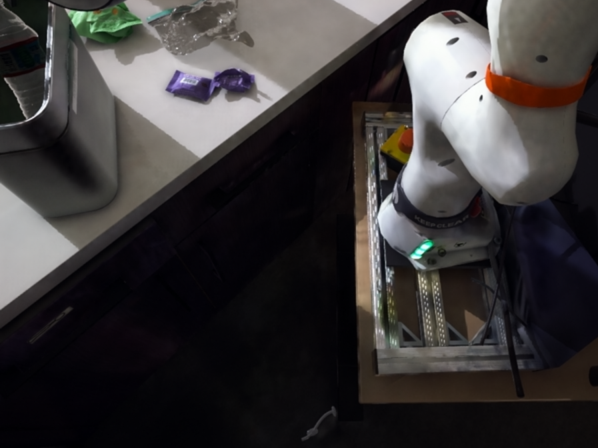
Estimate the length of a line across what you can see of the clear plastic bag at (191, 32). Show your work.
Actual size ≈ 14.5 cm
Edges: (162, 42), (236, 18)
Size in pixels = √((236 - 162)² + (42 - 18)²) = 78 px
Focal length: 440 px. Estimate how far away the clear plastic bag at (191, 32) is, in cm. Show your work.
Distance = focal length × actual size / size in pixels = 440 × 14.5 / 78 = 81.8 cm
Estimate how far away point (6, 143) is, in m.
0.488
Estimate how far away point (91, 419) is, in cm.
109.5
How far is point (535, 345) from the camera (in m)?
0.699
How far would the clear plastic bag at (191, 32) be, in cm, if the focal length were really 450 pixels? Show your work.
Distance = focal length × actual size / size in pixels = 450 × 14.5 / 78 = 83.7 cm
